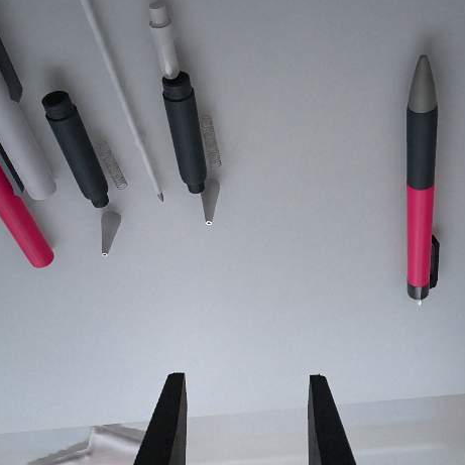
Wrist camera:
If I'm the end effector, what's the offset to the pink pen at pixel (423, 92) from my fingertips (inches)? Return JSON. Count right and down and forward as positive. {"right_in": 2.1, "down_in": -1.9, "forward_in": 3.2}
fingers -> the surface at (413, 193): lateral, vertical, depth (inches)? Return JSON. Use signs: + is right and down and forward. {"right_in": 2.4, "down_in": -0.2, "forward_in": 3.7}
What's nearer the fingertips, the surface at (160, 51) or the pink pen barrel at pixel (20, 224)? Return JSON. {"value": "surface at (160, 51)"}
